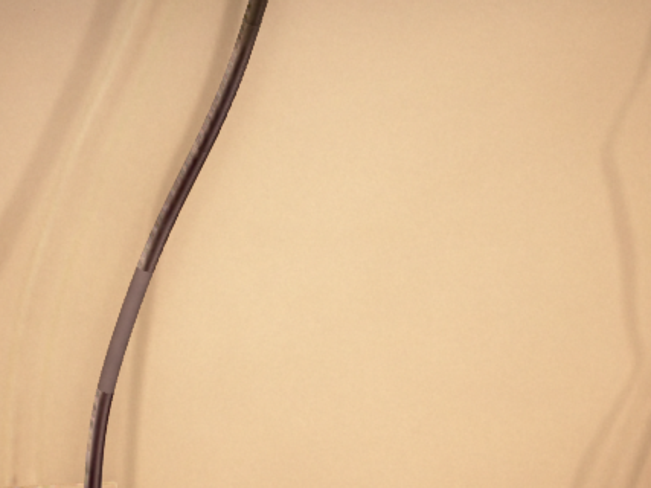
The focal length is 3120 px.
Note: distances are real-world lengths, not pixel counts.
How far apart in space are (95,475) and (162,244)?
3.26 inches

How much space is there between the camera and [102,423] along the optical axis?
1003 mm

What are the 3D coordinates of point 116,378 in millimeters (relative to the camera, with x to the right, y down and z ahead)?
(-67, 43, 998)

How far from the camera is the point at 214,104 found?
96.7 cm

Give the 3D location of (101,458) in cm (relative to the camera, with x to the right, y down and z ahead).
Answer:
(-7.2, 6.9, 100.8)

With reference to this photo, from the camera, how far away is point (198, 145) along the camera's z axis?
0.97 m

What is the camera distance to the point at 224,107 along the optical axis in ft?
3.17

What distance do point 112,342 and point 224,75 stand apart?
96mm

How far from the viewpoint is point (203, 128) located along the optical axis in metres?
0.97

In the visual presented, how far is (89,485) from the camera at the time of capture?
1011 millimetres

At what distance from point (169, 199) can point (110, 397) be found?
0.07 meters

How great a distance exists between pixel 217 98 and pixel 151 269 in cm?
6.0

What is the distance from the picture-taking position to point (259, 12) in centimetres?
95.5

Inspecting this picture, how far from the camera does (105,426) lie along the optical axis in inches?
39.53

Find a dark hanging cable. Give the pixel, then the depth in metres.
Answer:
[95, 459], 1.007 metres
